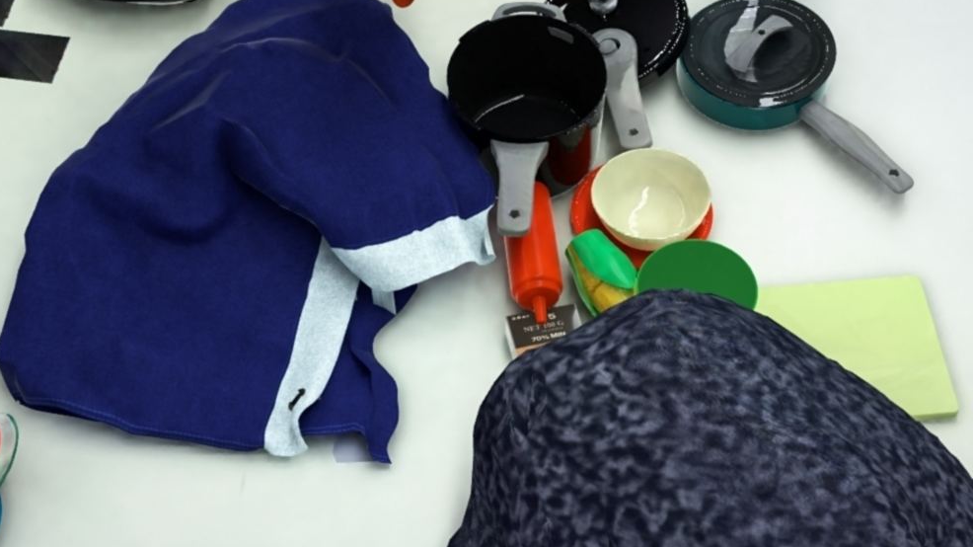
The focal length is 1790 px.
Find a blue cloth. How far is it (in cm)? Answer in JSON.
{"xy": [279, 136], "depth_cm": 123.9}
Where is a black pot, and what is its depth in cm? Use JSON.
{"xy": [522, 93], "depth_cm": 134.5}
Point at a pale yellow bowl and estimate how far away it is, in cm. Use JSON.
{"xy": [647, 202], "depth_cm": 127.7}
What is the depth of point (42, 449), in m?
1.20
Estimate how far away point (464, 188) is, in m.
1.23
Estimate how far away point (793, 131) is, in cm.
131.1
